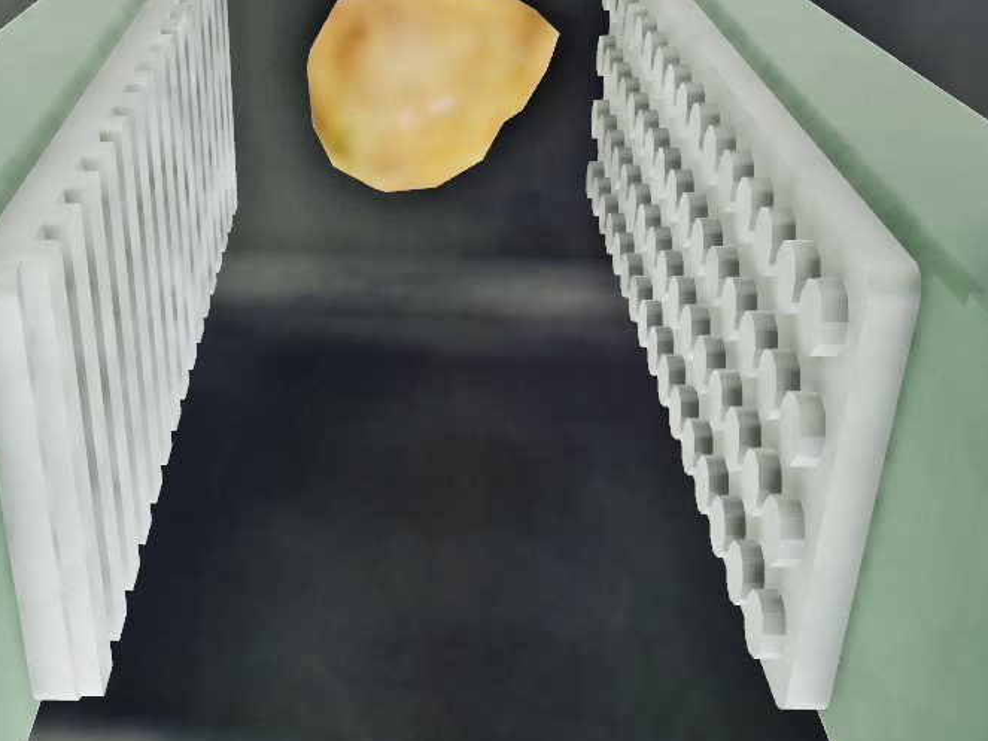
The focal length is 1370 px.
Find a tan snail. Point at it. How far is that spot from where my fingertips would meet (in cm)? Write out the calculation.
Where the fingertips would meet: pixel (411, 84), depth ≈ 11.3 cm
Tan snail: pixel (391, 99), depth ≈ 11.5 cm
Forward = object depth - fingertip depth = 11.5 - 11.3 = 0.2 cm
Right of the fingertips ≈ -0.2 cm
Down from the fingertips ≈ 0.1 cm
Total distance = √(forward² + right² + down²) = √(0.2² + (-0.2)² + 0.1²) = 0.3 cm
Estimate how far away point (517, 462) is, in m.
0.123
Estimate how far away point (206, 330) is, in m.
0.144
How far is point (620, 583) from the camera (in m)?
0.110
